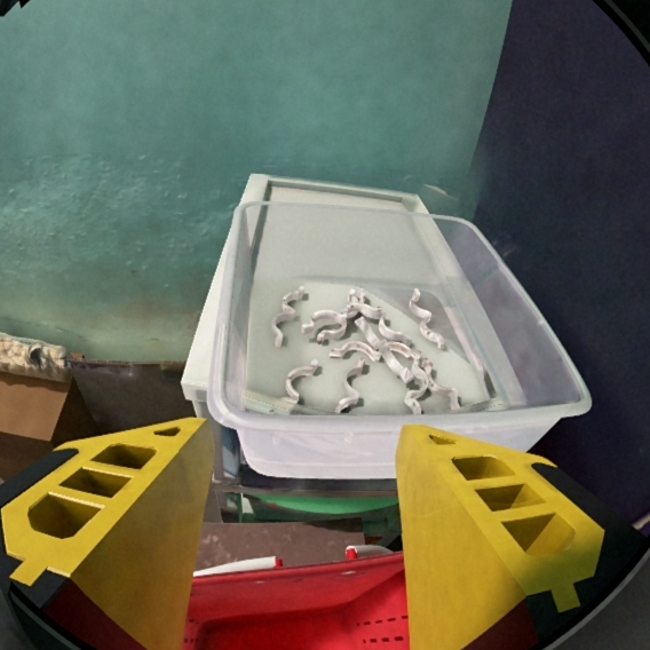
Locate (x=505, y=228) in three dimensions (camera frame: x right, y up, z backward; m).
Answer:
(0.247, 0.129, -0.479)

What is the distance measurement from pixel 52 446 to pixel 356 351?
0.777m

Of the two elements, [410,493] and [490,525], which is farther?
[410,493]

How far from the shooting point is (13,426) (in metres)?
0.666

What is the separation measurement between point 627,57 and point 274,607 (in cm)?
62.4

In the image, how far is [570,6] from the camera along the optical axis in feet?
0.907

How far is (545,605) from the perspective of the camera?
0.032 m

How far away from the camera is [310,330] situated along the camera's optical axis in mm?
317

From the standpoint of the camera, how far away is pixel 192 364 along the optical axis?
269 mm

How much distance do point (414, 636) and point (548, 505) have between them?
46mm

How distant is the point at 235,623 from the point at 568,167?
0.598 meters

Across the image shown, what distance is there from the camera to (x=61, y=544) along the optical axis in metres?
0.037

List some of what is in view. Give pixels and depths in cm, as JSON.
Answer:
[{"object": "clear plastic tub", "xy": [476, 304], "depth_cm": 33.7}, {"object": "green drawer", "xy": [329, 509], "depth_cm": 38.6}]

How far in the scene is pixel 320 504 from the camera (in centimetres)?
39.0

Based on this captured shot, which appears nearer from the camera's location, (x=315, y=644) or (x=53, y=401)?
(x=315, y=644)

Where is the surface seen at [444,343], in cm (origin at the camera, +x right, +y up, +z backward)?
(10.6, -1.7, -33.2)

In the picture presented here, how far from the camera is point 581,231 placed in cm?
33.9

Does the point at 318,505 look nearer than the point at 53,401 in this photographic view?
Yes
